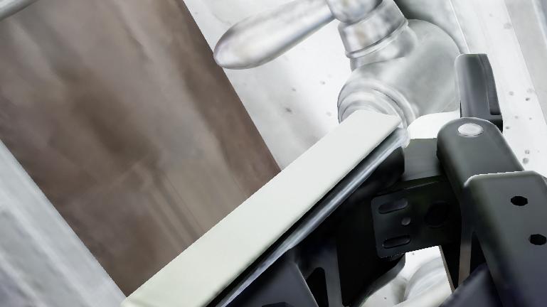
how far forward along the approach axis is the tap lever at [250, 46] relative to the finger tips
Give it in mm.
111 millimeters
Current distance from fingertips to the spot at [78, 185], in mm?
231 millimeters
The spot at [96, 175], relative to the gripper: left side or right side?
left
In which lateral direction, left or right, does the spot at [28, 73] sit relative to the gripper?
left
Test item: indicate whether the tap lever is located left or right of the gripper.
left
